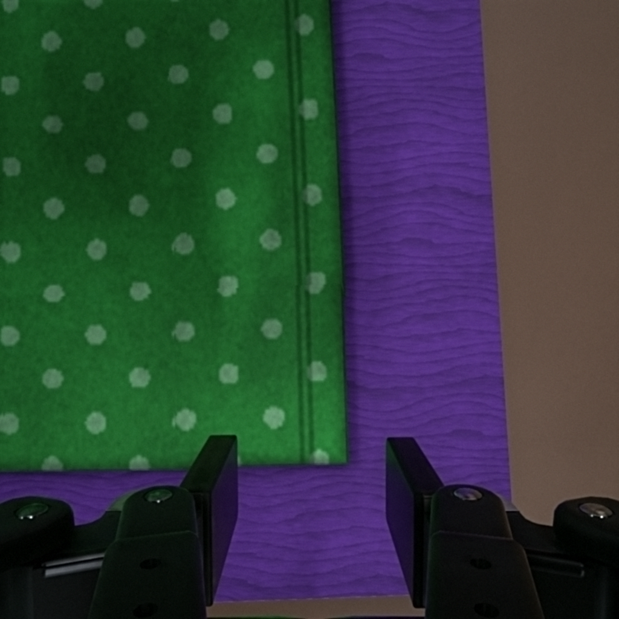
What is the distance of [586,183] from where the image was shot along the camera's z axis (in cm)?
31.7

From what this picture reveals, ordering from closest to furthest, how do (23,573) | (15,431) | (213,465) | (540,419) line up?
(23,573)
(213,465)
(15,431)
(540,419)

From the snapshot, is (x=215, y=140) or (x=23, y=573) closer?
(x=23, y=573)

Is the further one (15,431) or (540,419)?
(540,419)

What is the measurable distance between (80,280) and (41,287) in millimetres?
17

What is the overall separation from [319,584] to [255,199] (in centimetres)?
16.0

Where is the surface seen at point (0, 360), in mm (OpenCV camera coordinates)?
(-128, 21, 225)

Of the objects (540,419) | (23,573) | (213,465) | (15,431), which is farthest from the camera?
(540,419)

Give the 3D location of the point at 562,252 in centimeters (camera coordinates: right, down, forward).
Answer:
(14.6, -3.3, 31.5)

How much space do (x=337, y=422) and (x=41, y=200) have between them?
0.15 meters

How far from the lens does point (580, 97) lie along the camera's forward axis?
319 mm

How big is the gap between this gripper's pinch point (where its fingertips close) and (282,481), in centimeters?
9.1

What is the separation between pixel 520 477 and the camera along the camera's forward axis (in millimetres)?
310

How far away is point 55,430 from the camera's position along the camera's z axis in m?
0.22

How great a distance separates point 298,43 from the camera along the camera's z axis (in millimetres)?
229

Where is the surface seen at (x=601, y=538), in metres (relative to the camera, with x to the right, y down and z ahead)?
(0.042, 0.033, 0.079)

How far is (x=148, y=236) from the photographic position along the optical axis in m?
0.23

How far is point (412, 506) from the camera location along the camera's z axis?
0.10 metres

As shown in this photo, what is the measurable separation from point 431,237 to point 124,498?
165mm

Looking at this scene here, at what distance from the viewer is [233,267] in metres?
0.23

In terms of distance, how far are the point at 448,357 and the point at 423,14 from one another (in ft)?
0.48

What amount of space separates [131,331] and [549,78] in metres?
0.28

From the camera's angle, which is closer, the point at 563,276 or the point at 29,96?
the point at 29,96

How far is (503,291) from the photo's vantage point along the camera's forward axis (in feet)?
1.03

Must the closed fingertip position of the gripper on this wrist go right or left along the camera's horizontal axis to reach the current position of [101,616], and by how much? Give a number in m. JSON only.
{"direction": "left", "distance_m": 0.021}

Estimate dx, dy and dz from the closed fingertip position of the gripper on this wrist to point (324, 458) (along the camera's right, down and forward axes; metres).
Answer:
(0.006, 0.018, 0.081)

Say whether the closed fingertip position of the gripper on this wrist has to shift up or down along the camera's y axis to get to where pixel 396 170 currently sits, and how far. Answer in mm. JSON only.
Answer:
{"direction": "up", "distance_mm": 101}
